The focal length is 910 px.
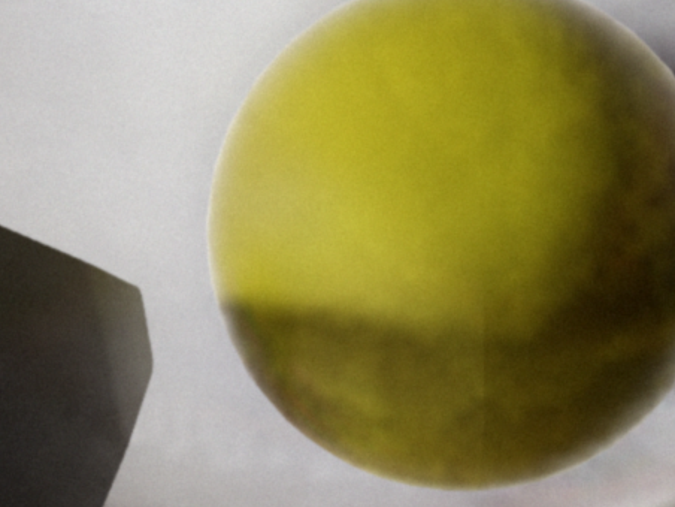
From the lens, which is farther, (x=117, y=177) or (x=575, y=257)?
(x=117, y=177)

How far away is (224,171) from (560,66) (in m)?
0.037

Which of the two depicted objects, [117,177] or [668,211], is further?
[117,177]

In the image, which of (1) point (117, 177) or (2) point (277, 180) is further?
(1) point (117, 177)

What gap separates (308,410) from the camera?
0.097 m

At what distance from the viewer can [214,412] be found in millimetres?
160

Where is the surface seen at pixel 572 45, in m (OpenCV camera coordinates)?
(0.023, -0.020, 0.089)

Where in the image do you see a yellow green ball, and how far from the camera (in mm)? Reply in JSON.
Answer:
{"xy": [426, 213], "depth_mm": 83}

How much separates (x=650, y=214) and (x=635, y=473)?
0.097m

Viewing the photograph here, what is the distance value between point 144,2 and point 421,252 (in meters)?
0.065

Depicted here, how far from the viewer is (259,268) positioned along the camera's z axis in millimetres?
93

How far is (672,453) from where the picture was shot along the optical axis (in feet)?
0.541

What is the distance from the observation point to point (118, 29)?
0.422ft

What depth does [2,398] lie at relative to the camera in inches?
2.74

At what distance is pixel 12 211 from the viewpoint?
5.66 inches

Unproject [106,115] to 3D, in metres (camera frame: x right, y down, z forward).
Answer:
(-0.033, -0.020, 0.135)

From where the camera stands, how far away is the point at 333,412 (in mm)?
94
